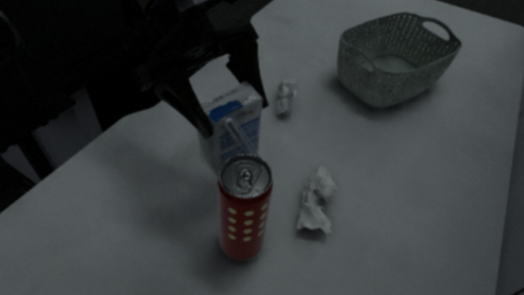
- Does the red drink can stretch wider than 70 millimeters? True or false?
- false
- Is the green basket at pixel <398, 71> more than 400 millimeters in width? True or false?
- false
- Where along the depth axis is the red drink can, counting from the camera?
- The camera is 383 millimeters from the red drink can.
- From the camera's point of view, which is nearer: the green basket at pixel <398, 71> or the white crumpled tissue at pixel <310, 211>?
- The white crumpled tissue is closer.
